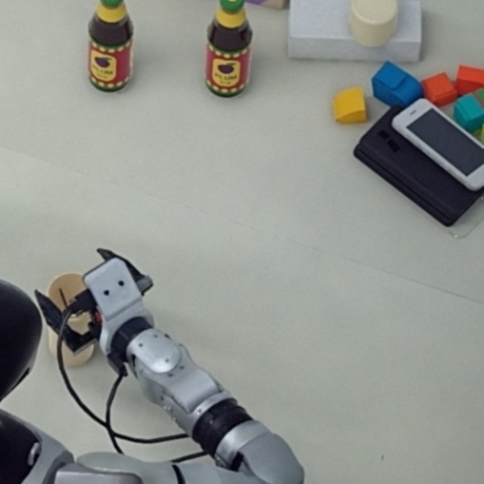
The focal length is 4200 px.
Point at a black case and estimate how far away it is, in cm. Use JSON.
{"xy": [407, 161], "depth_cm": 480.1}
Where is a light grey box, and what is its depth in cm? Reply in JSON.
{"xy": [326, 18], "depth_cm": 489.6}
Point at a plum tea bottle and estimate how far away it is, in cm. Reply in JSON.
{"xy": [116, 36], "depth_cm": 480.5}
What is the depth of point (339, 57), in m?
4.913
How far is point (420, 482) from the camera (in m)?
4.608
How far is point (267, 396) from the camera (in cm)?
467.3
